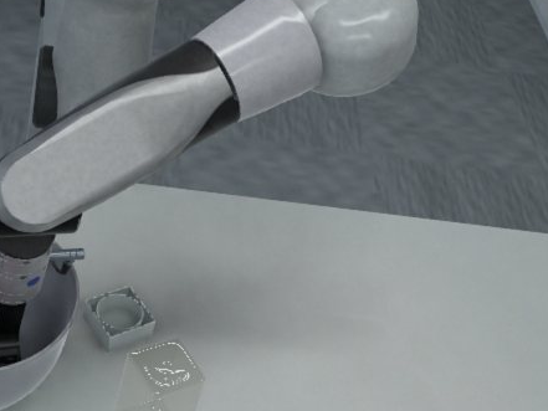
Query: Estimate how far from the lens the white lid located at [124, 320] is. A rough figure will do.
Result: 113 centimetres
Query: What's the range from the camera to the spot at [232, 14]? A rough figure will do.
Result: 89 centimetres
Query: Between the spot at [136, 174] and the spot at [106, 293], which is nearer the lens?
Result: the spot at [136, 174]
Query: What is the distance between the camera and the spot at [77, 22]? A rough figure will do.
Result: 121 centimetres
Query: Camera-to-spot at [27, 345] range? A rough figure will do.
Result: 105 centimetres
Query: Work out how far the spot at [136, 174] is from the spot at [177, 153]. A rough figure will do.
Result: 4 centimetres
